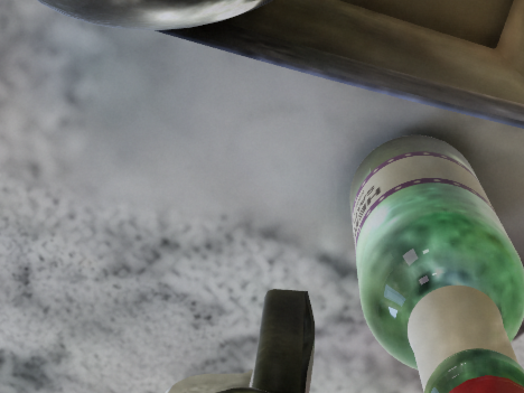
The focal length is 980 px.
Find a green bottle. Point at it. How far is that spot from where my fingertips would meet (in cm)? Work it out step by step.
Where the fingertips would meet: pixel (456, 344), depth ≈ 16.8 cm
Green bottle: pixel (411, 277), depth ≈ 26.7 cm
Forward = object depth - fingertip depth = 26.7 - 16.8 = 9.9 cm
Right of the fingertips ≈ 0.5 cm
Down from the fingertips ≈ 0.4 cm
Distance = √(forward² + right² + down²) = √(9.9² + 0.5² + 0.4²) = 9.9 cm
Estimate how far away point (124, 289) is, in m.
0.387
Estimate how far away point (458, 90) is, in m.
0.264
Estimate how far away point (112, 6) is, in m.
0.200
